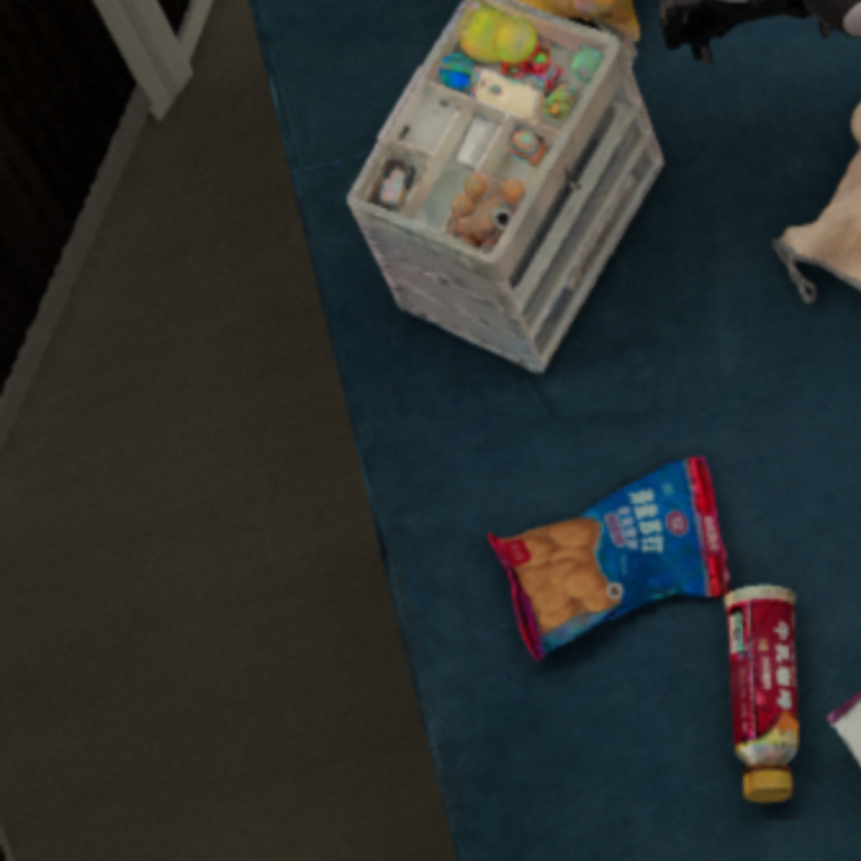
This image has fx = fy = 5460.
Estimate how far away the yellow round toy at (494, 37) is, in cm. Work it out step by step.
True span ~ 6.2 cm
Opposite edges: (460, 24), (532, 51)
Span in pixels = sqrt((532 - 460)**2 + (51 - 24)**2) = 77 px
Distance = focal length * true span / span in pixels = 5460 * 6.2 / 77 = 439.6 cm
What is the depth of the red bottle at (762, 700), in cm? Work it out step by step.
True span ~ 14.7 cm
Opposite edges: (760, 586), (764, 770)
Span in pixels = sqrt((764 - 760)**2 + (770 - 586)**2) = 184 px
Distance = focal length * true span / span in pixels = 5460 * 14.7 / 184 = 436.2 cm
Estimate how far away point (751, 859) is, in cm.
427.8
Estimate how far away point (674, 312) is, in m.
4.45
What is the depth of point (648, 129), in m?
4.42
